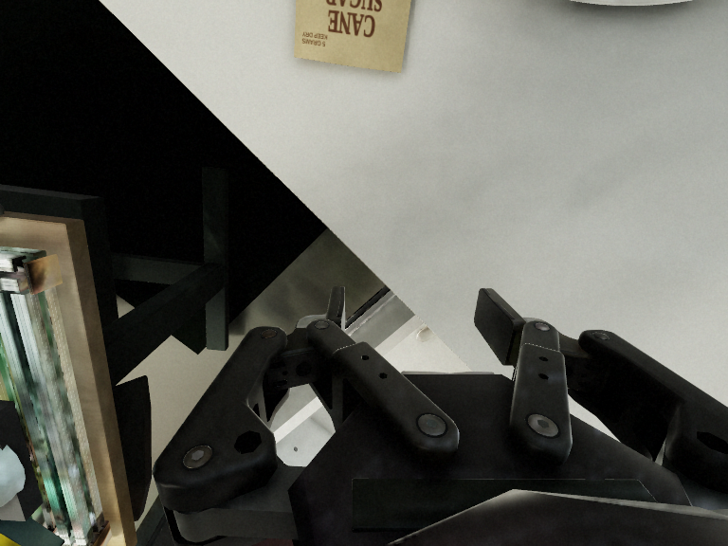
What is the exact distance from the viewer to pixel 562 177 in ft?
0.651

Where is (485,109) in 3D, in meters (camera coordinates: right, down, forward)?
(0.073, -0.098, 0.184)

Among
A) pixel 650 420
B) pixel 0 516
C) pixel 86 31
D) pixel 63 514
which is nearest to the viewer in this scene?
pixel 650 420

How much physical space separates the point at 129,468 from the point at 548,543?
772 mm

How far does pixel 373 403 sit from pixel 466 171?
16.5 cm

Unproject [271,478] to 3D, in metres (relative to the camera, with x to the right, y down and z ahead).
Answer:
(-0.021, 0.046, 0.069)

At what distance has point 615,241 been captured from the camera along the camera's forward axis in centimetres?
21.3

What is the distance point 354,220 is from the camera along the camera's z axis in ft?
0.670

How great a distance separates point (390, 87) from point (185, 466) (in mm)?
195

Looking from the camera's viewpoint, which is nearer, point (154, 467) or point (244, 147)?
point (154, 467)

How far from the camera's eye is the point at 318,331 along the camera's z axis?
0.111 m

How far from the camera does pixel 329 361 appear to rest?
0.326 ft

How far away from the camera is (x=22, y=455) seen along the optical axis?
0.380 metres

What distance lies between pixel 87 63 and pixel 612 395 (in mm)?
1359

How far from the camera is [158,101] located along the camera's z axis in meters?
0.935

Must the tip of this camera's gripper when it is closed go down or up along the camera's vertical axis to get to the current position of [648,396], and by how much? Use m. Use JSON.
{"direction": "down", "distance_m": 0.023}

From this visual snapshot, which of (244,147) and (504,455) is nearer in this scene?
(504,455)

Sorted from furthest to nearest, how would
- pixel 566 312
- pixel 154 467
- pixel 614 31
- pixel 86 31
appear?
pixel 86 31
pixel 566 312
pixel 614 31
pixel 154 467

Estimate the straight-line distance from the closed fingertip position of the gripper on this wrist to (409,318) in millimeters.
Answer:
142

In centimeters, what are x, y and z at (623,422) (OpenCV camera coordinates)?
(8.3, 4.8, 9.9)

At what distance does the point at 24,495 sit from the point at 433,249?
23.12 inches

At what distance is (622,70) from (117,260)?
1.239 metres

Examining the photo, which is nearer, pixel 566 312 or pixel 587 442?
pixel 587 442

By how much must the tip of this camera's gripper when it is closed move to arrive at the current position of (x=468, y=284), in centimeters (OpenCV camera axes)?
(5.0, -0.5, 5.1)

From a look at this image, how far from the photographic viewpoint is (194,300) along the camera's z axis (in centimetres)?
85.7

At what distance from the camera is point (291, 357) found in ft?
0.355

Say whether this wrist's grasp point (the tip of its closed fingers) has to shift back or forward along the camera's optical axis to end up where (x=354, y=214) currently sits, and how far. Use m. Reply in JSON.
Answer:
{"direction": "forward", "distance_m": 0.033}
